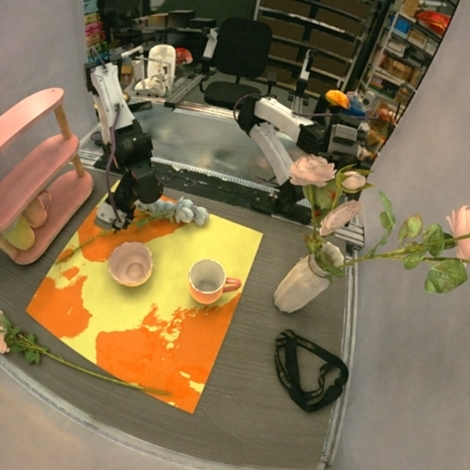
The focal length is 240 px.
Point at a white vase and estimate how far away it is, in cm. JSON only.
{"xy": [301, 281], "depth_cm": 46.3}
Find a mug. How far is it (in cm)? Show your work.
Pixel: (205, 285)
Endpoints: (202, 259), (220, 295)
Size in the image = sqrt((220 - 202)**2 + (295 - 259)**2) = 40 px
Physical size ~ 9.2 cm
Distance from the camera = focal length * physical size / size in the image = 240 * 9.2 / 40 = 55.2 cm
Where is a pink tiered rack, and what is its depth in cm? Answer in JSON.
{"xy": [41, 161], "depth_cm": 52.0}
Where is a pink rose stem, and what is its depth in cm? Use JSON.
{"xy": [437, 276], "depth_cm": 20.8}
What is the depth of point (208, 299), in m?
0.523
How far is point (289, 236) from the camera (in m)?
0.736
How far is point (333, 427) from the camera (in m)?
0.450
